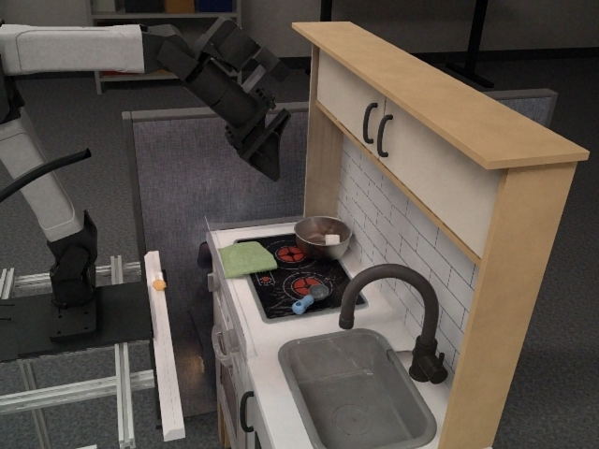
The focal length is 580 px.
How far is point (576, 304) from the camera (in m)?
2.156
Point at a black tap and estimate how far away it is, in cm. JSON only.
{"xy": [436, 373], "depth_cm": 84.2}
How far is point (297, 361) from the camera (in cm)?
95.6
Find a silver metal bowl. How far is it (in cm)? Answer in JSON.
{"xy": [309, 238], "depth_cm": 122.7}
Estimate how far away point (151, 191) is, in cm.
125.8
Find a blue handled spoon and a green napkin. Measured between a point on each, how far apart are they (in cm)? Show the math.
Blue handled spoon: pixel (303, 303), depth ≈ 101.3 cm
Green napkin: pixel (256, 261), depth ≈ 113.5 cm
Difference across the image ≈ 11.2 cm
Depth difference = 113.5 − 101.3 = 12.2 cm
Distance = √(difference across the image² + depth difference²) = √(11.2² + 12.2²) = 16.6 cm
